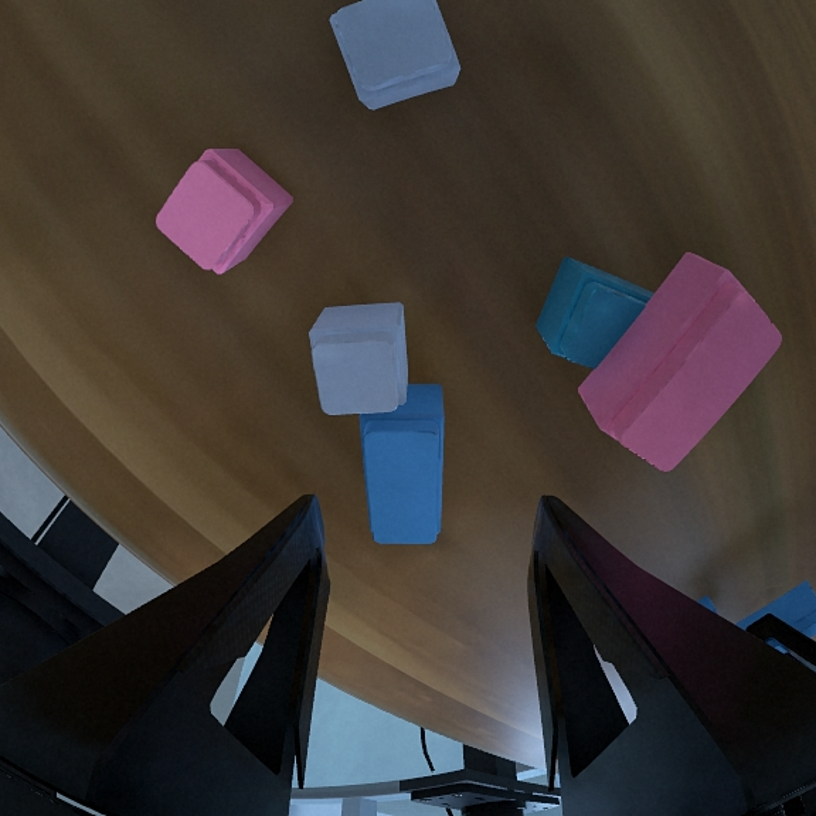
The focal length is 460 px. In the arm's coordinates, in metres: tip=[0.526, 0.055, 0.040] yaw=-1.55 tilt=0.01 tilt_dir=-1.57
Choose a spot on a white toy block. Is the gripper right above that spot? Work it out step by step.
White toy block: pixel (384, 46)
Going straight down, the gripper lands at: (425, 485)
Error right in the picture ≈ -0.007 m
Error up in the picture ≈ 0.095 m
Picture right, in the arm's axes = (cos(yaw), sin(yaw)) = (cos(-1.55), sin(-1.55)) = (0.021, -1.000)
Picture up, in the arm's axes = (-sin(yaw), cos(yaw)) = (1.000, 0.021)
Move = error right × picture right + error up × picture up = -0.007 × (0.021, -1.000) + 0.095 × (1.000, 0.021) = (0.095, 0.009) m
Goal = tip + move = (0.526, 0.055) + (0.095, 0.009) = (0.621, 0.064) m
Length of the move = √(0.095² + 0.009²) = 0.095 m
Lined up (within 0.02 m)? 0.095 ≥ 0.02, so no
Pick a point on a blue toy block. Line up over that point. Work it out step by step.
Blue toy block: pixel (407, 456)
Going straight down, the gripper lands at: (425, 485)
Error right in the picture ≈ -0.004 m
Error up in the picture ≈ 0.009 m
Picture right, in the arm's axes = (cos(yaw), sin(yaw)) = (cos(-1.55), sin(-1.55)) = (0.021, -1.000)
Picture up, in the arm's axes = (-sin(yaw), cos(yaw)) = (1.000, 0.021)
Move = error right × picture right + error up × picture up = -0.004 × (0.021, -1.000) + 0.009 × (1.000, 0.021) = (0.009, 0.004) m
Goal = tip + move = (0.526, 0.055) + (0.009, 0.004) = (0.535, 0.059) m
Length of the move = √(0.009² + 0.004²) = 0.010 m
Lined up before moving (within 0.02 m)? 0.010 < 0.02, so yes
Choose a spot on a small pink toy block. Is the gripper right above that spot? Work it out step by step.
Small pink toy block: pixel (234, 186)
Going straight down, the gripper lands at: (425, 485)
Error right in the picture ≈ -0.037 m
Error up in the picture ≈ 0.071 m
Picture right, in the arm's axes = (cos(yaw), sin(yaw)) = (cos(-1.55), sin(-1.55)) = (0.021, -1.000)
Picture up, in the arm's axes = (-sin(yaw), cos(yaw)) = (1.000, 0.021)
Move = error right × picture right + error up × picture up = -0.037 × (0.021, -1.000) + 0.071 × (1.000, 0.021) = (0.070, 0.038) m
Goal = tip + move = (0.526, 0.055) + (0.070, 0.038) = (0.596, 0.093) m
Length of the move = √(0.070² + 0.038²) = 0.080 m
Lined up (within 0.02 m)? 0.080 ≥ 0.02, so no
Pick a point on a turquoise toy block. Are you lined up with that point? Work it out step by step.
Turquoise toy block: pixel (590, 326)
Going straight down, the gripper lands at: (425, 485)
Error right in the picture ≈ 0.035 m
Error up in the picture ≈ 0.041 m
Picture right, in the arm's axes = (cos(yaw), sin(yaw)) = (cos(-1.55), sin(-1.55)) = (0.021, -1.000)
Picture up, in the arm's axes = (-sin(yaw), cos(yaw)) = (1.000, 0.021)
Move = error right × picture right + error up × picture up = 0.035 × (0.021, -1.000) + 0.041 × (1.000, 0.021) = (0.042, -0.034) m
Goal = tip + move = (0.526, 0.055) + (0.042, -0.034) = (0.568, 0.021) m
Length of the move = √(0.042² + (-0.034)²) = 0.054 m
Lined up (within 0.02 m)? 0.054 ≥ 0.02, so no
